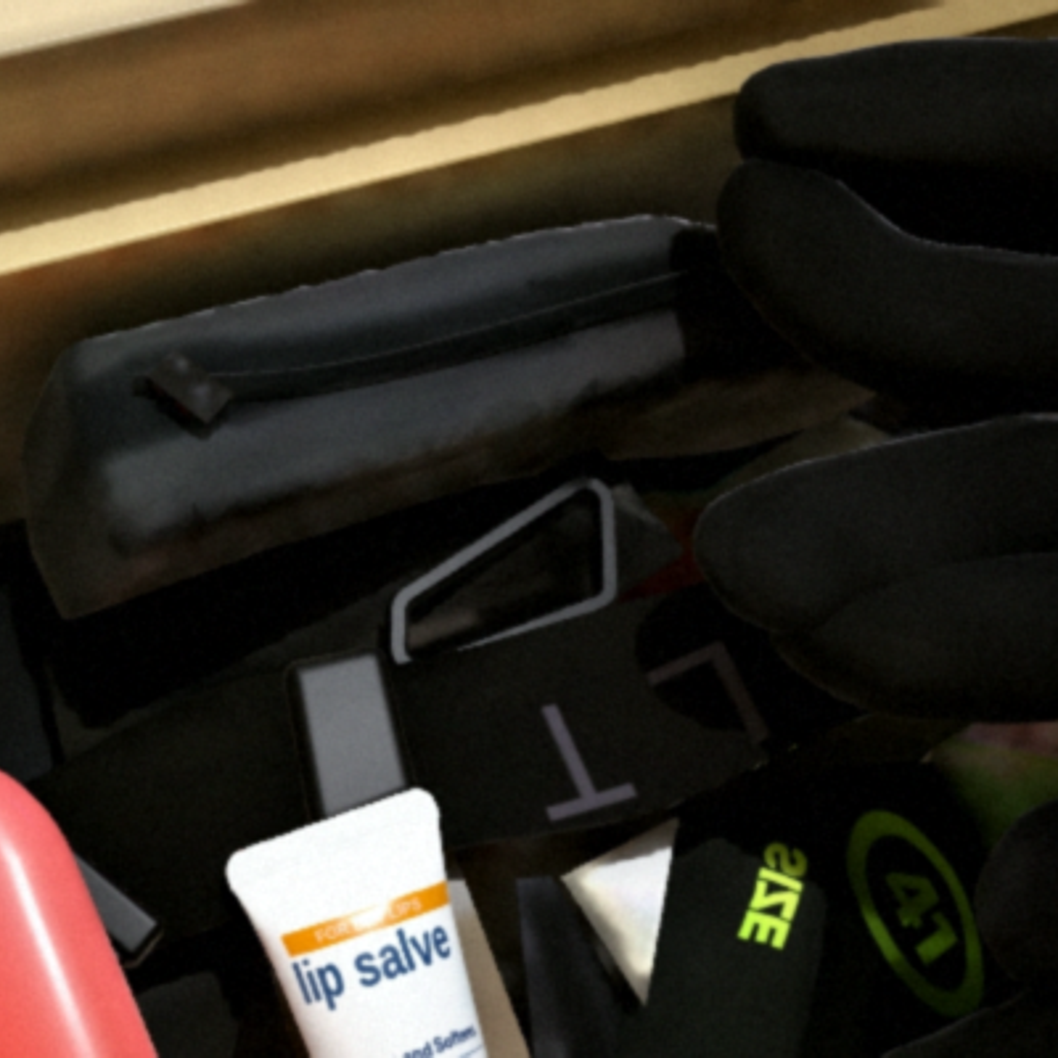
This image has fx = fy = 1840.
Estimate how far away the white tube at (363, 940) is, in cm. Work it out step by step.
Real size ≈ 2.5 cm
Edges: (269, 959), (454, 922)
Size in the image = sqrt((454 - 269)^2 + (959 - 922)^2) = 189 px
Distance from the camera = focal length * real size / size in the image = 1840 * 2.5 / 189 = 24.3 cm
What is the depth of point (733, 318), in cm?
26.2
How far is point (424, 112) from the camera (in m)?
0.245
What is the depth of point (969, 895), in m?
0.274
